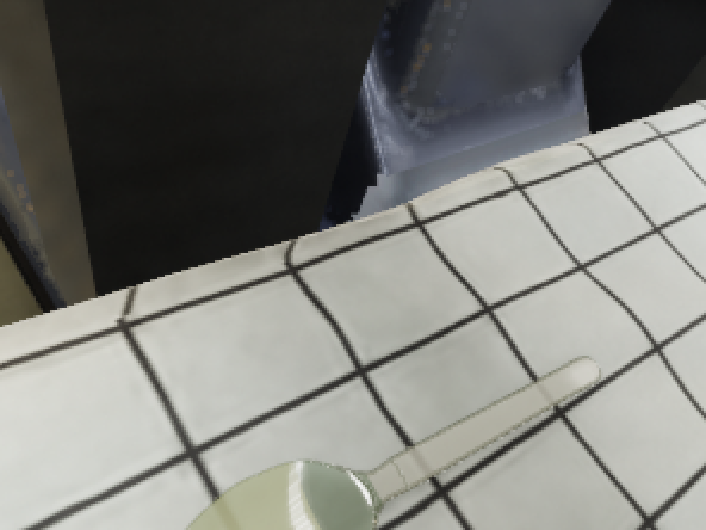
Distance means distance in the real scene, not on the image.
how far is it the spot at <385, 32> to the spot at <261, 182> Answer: around 14.7 cm
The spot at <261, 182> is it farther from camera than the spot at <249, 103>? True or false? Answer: true
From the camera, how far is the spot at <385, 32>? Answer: around 42.5 cm
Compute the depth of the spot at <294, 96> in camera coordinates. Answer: around 31.6 cm
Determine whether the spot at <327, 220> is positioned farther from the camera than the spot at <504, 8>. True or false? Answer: true
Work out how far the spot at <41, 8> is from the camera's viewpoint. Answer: around 23.1 cm
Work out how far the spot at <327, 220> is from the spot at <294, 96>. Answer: around 22.2 cm
